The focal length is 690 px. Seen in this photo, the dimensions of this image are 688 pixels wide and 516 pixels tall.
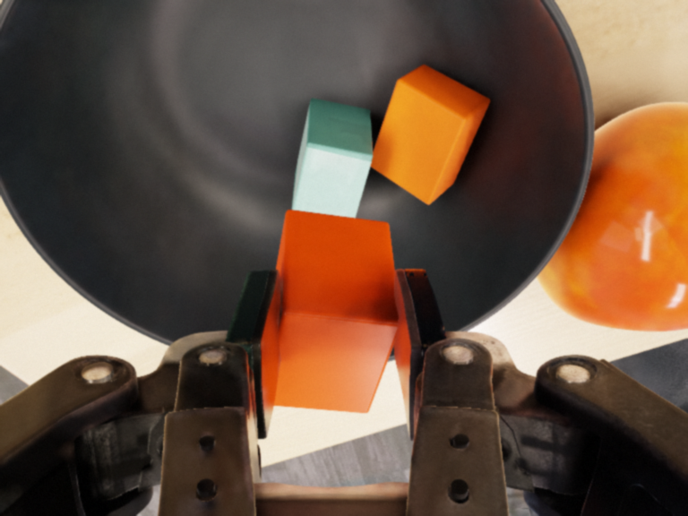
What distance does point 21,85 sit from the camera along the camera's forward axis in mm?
196

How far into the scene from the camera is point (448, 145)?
0.750ft

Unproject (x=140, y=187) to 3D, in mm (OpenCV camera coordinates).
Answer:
(-75, -26, 255)

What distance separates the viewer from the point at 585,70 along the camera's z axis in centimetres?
17.4

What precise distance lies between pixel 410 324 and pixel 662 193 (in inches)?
4.50

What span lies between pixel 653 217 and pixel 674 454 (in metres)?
0.129

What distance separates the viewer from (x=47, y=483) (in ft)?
0.334

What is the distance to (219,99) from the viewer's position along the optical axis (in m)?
0.250

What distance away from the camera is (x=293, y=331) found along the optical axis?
0.157m

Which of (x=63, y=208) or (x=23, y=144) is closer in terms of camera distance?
(x=23, y=144)

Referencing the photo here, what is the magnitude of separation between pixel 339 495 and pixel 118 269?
174 millimetres

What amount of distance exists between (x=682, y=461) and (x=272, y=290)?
0.281 ft

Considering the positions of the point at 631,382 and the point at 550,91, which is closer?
the point at 631,382

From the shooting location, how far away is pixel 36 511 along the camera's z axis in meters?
0.101

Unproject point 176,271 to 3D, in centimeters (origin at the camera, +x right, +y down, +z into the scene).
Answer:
(-6.3, 0.5, 26.1)

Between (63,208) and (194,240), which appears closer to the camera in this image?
(63,208)

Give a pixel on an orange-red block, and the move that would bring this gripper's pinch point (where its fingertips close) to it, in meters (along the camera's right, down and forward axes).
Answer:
[357, 312], offset (0.005, 0.000, -0.010)

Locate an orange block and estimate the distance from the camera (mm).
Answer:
[409, 128], 235 mm

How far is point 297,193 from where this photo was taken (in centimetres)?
23.8
